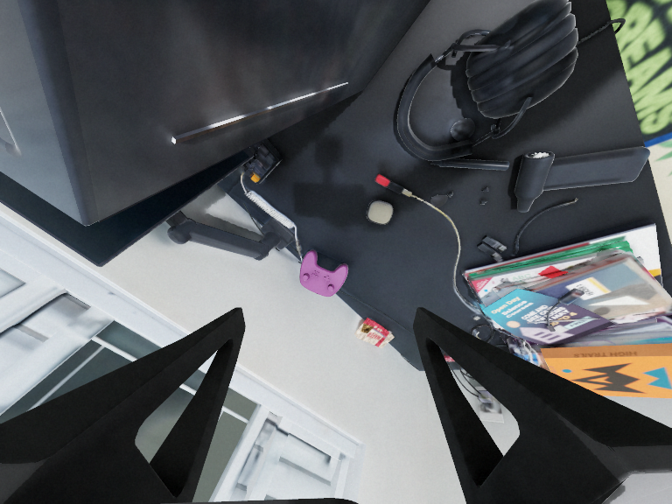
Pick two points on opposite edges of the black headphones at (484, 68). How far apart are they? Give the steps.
True span ~ 14.0 cm
Edge pixels: (462, 33), (517, 121)
Span in the image = sqrt((517 - 462)**2 + (121 - 33)**2) = 104 px
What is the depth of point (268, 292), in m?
0.64
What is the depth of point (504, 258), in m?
0.51
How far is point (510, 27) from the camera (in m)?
0.25
